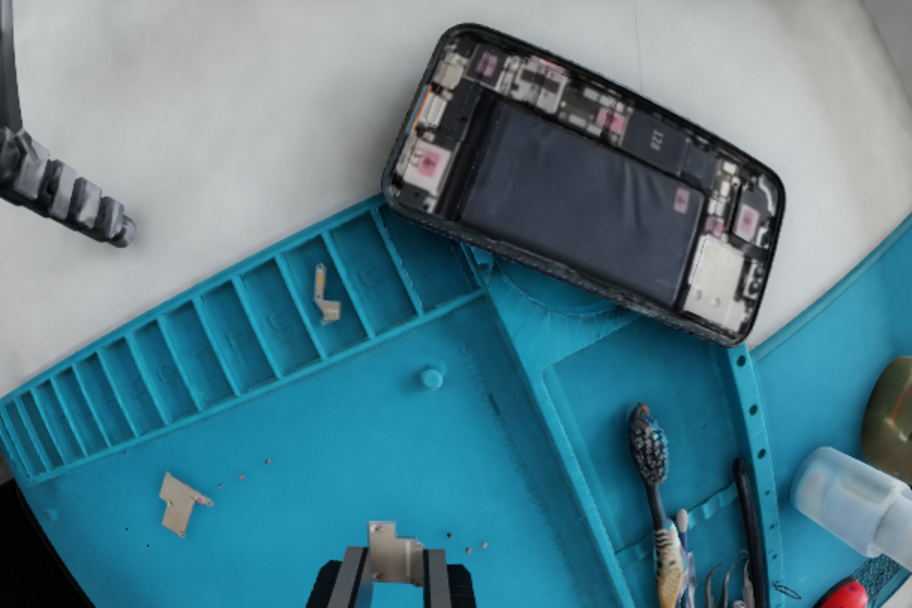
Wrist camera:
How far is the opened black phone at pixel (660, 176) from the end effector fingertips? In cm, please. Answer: The gap is 15.8 cm.
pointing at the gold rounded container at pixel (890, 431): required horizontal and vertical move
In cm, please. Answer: 24.9 cm right and 0.9 cm up, then it's aligned.
